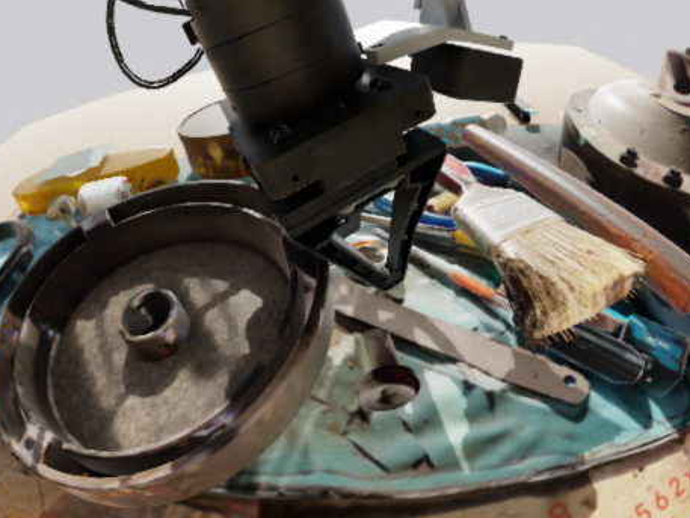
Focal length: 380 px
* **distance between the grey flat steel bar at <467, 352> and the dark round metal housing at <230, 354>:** 11 cm
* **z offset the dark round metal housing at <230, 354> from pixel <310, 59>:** 6 cm
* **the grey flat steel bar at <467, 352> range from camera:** 17 cm
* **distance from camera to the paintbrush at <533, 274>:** 15 cm
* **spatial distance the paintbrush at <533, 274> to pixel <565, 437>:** 8 cm
